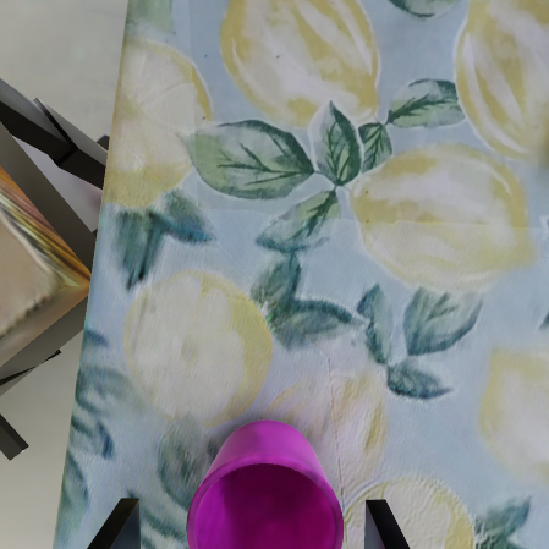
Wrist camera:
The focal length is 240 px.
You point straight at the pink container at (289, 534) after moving 0.015 m to the right and 0.026 m down.
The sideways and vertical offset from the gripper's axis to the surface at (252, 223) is 0.002 m to the left and 0.116 m up.
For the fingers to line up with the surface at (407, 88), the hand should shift 0.071 m to the right.
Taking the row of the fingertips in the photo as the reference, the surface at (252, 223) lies above it.
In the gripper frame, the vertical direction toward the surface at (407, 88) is up.
